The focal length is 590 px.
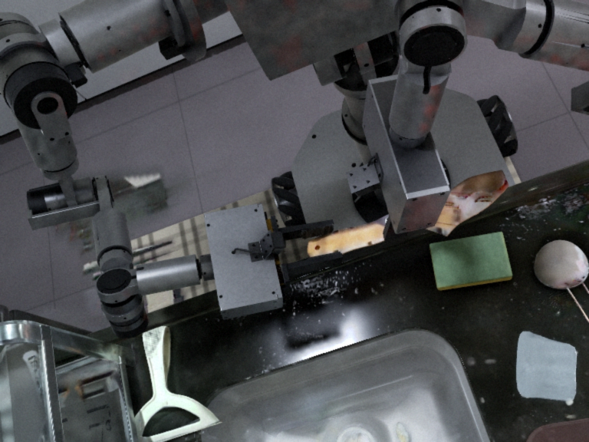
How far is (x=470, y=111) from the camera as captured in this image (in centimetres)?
154.1

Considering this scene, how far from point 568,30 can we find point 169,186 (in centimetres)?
175.8

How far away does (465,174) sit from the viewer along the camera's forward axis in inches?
58.51

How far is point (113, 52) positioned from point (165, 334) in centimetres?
47.5

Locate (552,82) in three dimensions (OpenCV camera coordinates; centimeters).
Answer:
(80.0, -42.9, 183.9)

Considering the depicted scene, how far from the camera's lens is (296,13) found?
2.513ft

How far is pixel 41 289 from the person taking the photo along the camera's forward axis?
2.110m

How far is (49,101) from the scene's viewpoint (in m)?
0.697

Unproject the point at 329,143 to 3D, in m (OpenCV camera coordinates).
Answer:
(0.096, -0.213, 1.626)

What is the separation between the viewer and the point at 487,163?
4.858 ft

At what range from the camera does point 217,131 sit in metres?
2.131

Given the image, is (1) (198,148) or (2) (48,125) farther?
(1) (198,148)

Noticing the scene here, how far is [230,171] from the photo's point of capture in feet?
6.751

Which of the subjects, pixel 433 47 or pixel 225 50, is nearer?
pixel 433 47

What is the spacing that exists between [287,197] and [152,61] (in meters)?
0.820

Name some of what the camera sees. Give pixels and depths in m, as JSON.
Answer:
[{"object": "round metal utensil", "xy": [563, 264], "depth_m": 0.845}, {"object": "white utensil", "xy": [162, 340], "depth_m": 0.985}, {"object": "wooden handled utensil", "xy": [481, 188], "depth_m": 0.770}, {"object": "pale rounded square", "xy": [539, 356], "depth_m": 0.839}]

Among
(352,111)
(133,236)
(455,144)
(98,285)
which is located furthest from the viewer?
(133,236)

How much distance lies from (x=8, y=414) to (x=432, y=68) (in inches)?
28.05
